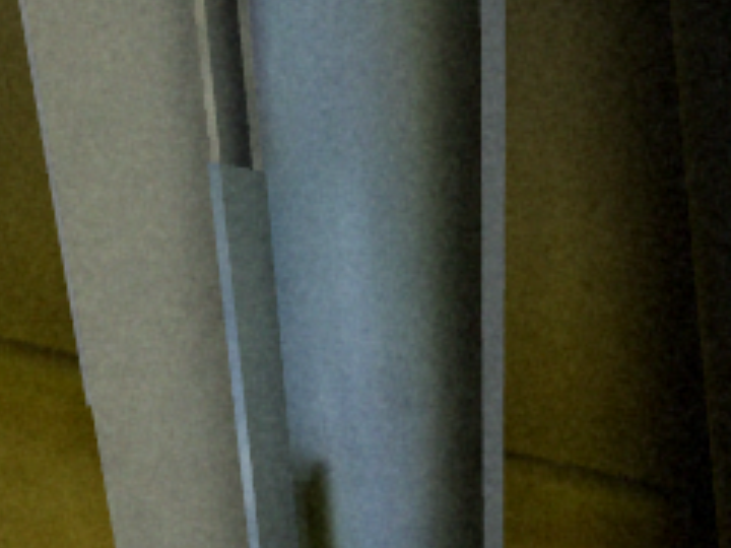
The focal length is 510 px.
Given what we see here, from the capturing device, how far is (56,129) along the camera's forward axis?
0.292 feet

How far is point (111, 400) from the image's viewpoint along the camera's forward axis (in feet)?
0.304

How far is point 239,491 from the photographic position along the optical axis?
89mm

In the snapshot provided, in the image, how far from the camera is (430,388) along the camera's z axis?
78 millimetres

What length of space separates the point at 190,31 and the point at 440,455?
0.071 m

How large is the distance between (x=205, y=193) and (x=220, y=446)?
0.131ft

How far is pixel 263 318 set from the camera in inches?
3.06

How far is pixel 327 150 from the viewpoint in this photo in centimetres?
7.8

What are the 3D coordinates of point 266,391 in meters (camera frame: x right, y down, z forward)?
(-0.013, 0.017, 0.078)

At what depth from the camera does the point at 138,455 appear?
0.093 m

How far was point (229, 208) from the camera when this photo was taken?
0.070m

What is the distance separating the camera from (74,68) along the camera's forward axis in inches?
3.43

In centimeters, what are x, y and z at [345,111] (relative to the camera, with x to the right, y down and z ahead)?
(-0.1, -2.2, 7.6)

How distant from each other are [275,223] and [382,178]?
17 millimetres

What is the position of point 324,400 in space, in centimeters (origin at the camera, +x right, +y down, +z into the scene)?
(-0.5, 2.0, 8.2)
